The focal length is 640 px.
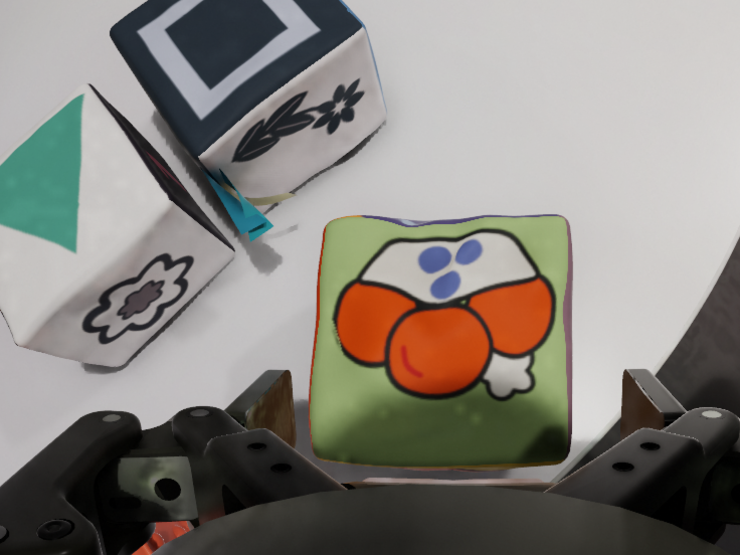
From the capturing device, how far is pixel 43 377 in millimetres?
284

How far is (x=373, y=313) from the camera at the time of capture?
0.187m

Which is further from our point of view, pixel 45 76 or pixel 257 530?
pixel 45 76

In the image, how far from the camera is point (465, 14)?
299 millimetres

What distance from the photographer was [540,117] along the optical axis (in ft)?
0.919

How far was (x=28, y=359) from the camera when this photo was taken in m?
0.288

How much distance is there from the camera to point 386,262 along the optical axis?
194mm

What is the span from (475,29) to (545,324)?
178mm

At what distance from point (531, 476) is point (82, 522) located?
19.9 cm

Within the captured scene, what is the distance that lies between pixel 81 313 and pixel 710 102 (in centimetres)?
29.1

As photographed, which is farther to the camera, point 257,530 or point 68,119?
point 68,119

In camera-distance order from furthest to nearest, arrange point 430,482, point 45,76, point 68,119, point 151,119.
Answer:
point 45,76, point 151,119, point 68,119, point 430,482

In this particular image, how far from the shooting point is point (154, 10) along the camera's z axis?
228mm

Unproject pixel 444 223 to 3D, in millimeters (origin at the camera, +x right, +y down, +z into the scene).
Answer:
(23, -17, 196)

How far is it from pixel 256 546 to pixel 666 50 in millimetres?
314

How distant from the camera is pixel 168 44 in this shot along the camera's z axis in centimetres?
22.1

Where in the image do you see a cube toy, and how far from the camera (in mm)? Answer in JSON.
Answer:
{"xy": [130, 227], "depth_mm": 209}

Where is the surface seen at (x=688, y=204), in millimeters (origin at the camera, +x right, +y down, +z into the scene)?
(141, -33, 260)
